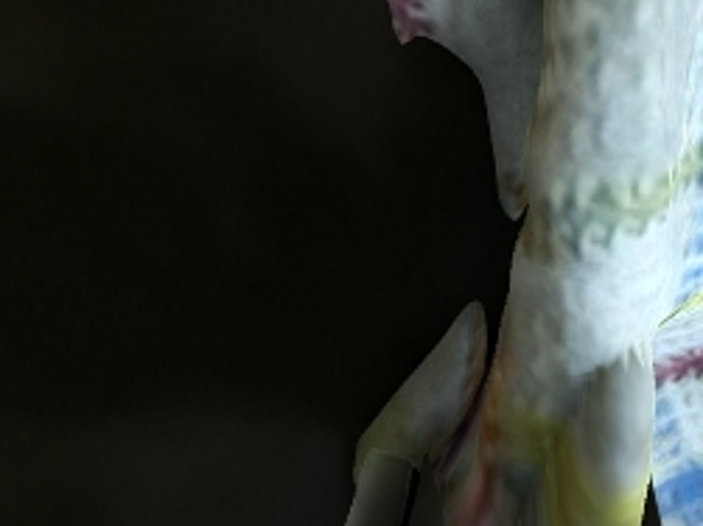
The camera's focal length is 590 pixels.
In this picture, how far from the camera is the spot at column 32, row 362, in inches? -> 4.4 in or so.
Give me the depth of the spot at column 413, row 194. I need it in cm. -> It's 9.5 cm away.
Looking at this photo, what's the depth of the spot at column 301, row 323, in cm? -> Depth: 10.6 cm.
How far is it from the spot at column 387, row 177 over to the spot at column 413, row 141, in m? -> Approximately 0.007 m.
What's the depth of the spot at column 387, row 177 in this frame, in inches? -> Roughly 3.7 in.
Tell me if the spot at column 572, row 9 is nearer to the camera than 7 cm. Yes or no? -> yes
